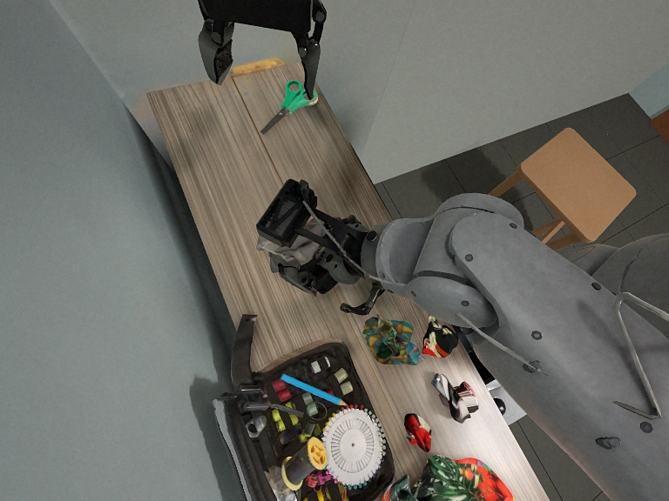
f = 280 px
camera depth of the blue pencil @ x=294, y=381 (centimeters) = 36
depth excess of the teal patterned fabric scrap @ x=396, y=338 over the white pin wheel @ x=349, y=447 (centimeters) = 5
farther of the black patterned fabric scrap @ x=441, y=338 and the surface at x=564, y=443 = black patterned fabric scrap @ x=441, y=338
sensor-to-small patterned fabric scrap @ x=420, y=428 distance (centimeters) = 36
